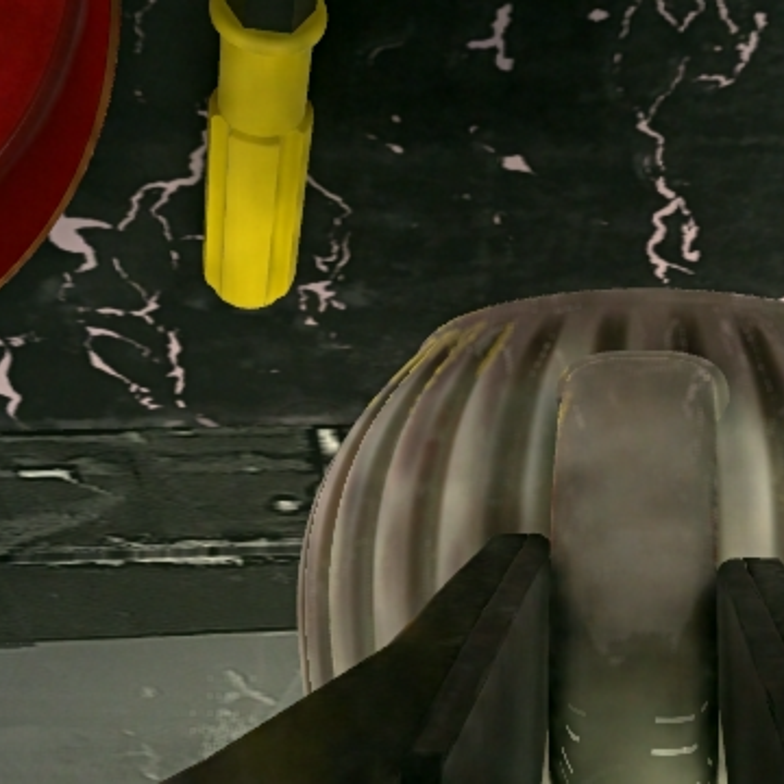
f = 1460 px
**Question:** What is the lateral distance, with direction, from the gripper tips to the yellow screwdriver near (277, 151)?
**Answer:** Left: 68 mm.

**Question:** Guess how far the yellow screwdriver near (277, 151) is from the lens.
**Answer:** 274 mm.

